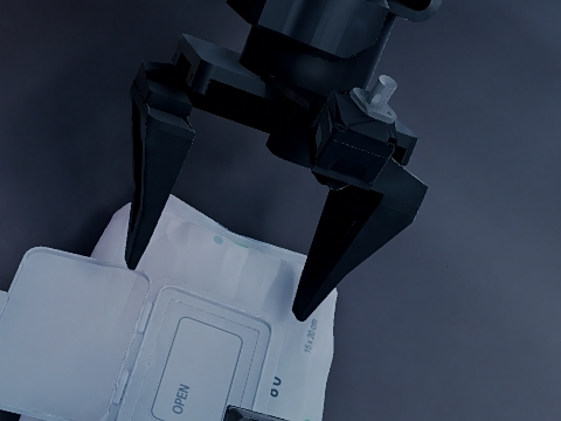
The point at 214,29 is at a depth of 790 millimeters.
The distance from the camera to the point at 81,291 is 627 millimeters.
The distance between the camera and the point at 430,416 comes out to 691 millimeters.
Measured from the camera, the farther of the point at 164,153 and the point at 28,47 is the point at 28,47.
Relative to the camera, the point at 434,401 sits at a depth of 697 millimeters.
The Euclidean distance from the point at 164,153 to the point at 430,416 measures 215 millimeters.
The Euclidean distance from the point at 28,47 to the point at 73,55 measures 24 millimeters.
Measured point to point, the point at 81,291 and the point at 214,29 are 221 millimeters apart.
